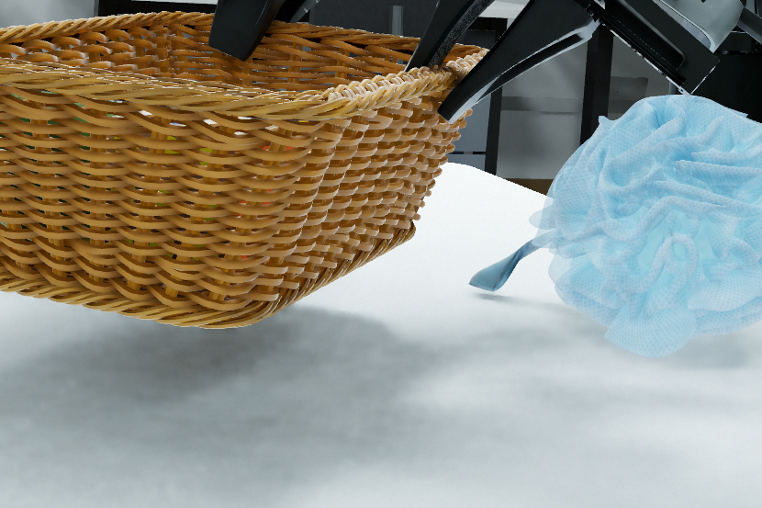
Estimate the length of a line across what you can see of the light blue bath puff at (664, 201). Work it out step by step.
Real span ≈ 12.4 cm
Opposite edges: (607, 340), (707, 98)
Apparent span = √((707 − 607)² + (340 − 98)²) = 262 px
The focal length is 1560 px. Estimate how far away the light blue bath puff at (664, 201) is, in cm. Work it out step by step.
Distance from the camera = focal length × real span ÷ apparent span = 1560 × 12.4 ÷ 262 = 73.8 cm
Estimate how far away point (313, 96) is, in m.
0.52
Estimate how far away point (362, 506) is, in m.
0.50
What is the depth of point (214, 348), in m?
0.68
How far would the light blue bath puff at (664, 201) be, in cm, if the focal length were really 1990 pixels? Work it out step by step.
Distance from the camera = focal length × real span ÷ apparent span = 1990 × 12.4 ÷ 262 = 94.2 cm
